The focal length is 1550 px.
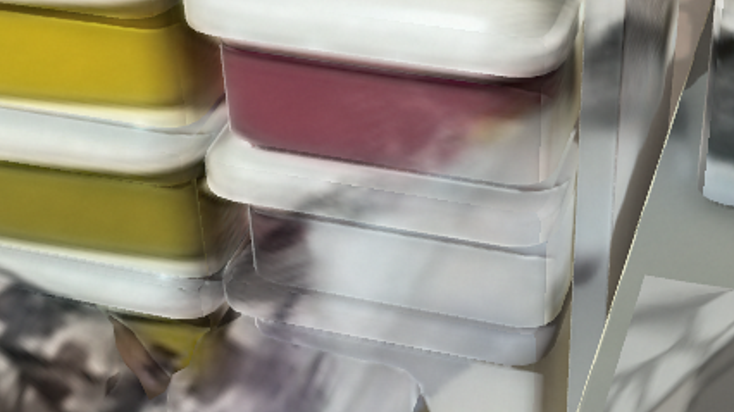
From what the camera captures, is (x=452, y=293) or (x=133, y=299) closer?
(x=452, y=293)

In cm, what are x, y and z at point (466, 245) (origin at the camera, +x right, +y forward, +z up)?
(3.2, 50.4, -1.3)

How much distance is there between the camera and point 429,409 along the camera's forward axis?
55.8 cm

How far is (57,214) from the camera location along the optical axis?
55.2 cm

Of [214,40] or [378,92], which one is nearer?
[378,92]

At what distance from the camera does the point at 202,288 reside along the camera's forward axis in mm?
553

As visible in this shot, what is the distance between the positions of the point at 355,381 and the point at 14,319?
124 mm

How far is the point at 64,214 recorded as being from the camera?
55.1 centimetres

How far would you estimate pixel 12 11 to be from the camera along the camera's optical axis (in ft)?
1.67

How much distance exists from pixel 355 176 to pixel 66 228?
119 millimetres

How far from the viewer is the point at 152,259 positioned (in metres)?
0.55

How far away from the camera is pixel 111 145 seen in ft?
1.71

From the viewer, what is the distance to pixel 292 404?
21.10 inches

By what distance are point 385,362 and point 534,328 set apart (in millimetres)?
62

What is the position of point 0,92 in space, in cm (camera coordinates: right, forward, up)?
(-12.5, 53.1, 3.9)

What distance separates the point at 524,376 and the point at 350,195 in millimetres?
96

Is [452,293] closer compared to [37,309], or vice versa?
[452,293]

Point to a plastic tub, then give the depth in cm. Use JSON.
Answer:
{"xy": [336, 42], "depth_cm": 46.1}
